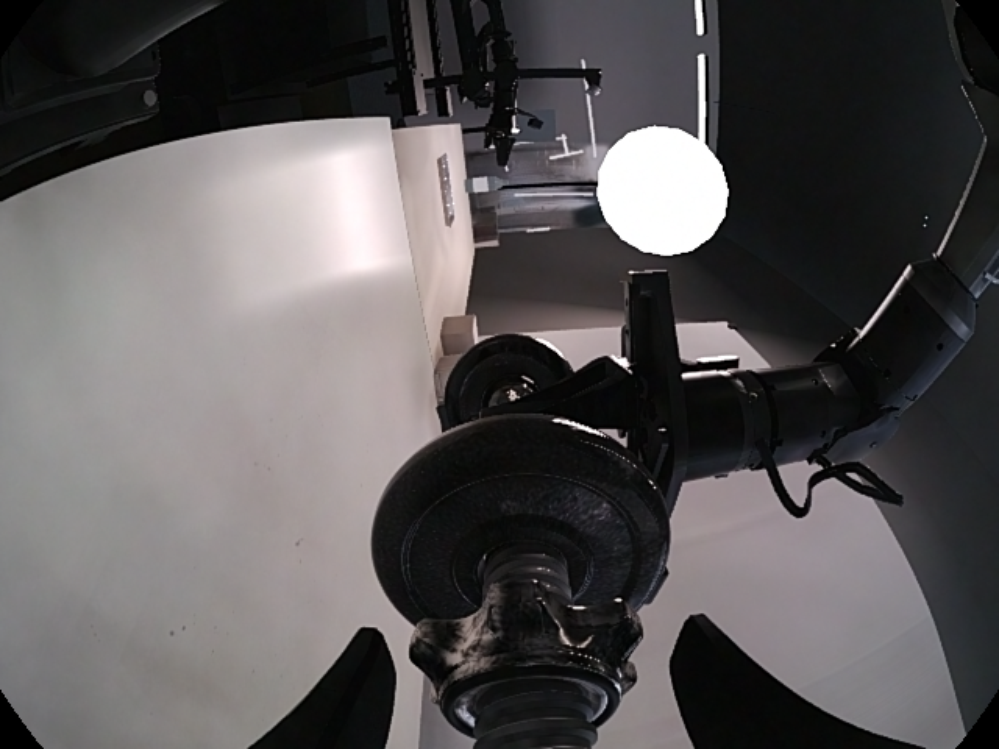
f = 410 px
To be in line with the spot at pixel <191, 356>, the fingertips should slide 187 mm to the left.
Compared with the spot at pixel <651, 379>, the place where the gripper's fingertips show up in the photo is lower.
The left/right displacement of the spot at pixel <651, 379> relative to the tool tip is 64 mm to the right.
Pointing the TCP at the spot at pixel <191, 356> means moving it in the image up.
